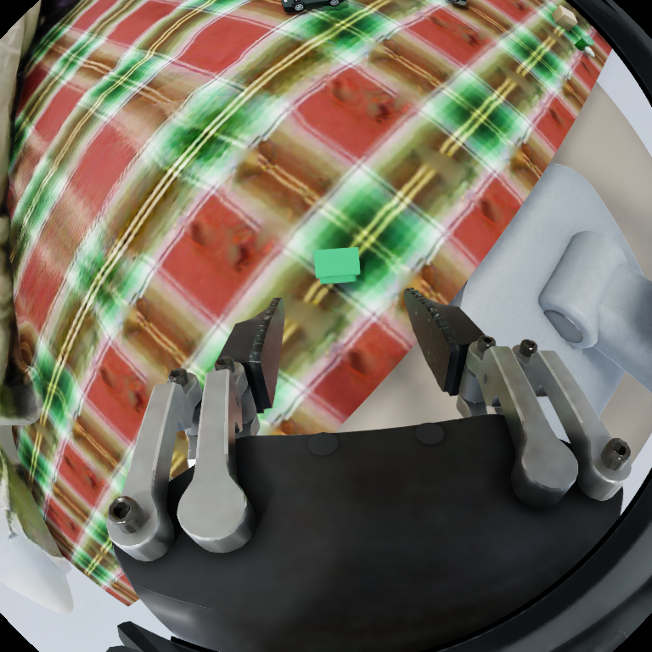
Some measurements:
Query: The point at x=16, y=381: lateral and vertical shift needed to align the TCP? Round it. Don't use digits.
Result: Left thirty-six centimetres and down ten centimetres
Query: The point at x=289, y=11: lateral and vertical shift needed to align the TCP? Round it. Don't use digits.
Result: Left four centimetres and up twenty-four centimetres
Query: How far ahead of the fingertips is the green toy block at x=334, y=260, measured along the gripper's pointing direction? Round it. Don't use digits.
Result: Five centimetres
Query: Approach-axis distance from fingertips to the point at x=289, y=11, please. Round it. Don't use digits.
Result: Sixteen centimetres
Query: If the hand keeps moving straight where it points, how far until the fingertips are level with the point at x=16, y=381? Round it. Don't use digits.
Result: Three centimetres
